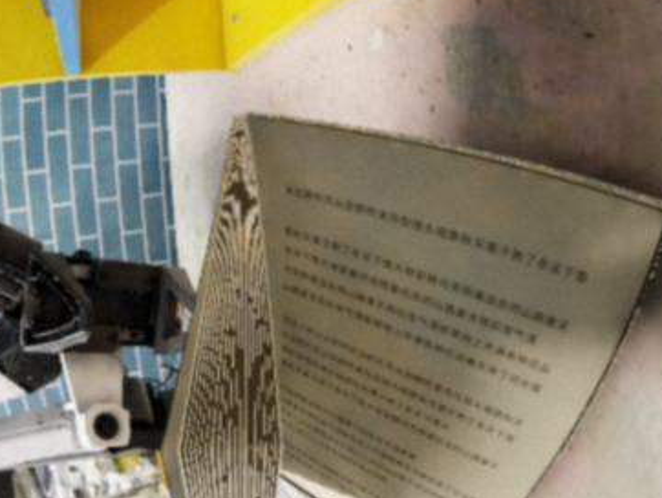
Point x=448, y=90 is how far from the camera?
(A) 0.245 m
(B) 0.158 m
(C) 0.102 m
B
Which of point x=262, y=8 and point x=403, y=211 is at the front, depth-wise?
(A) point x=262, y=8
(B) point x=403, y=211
B
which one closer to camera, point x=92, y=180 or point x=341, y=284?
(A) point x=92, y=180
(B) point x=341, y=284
B
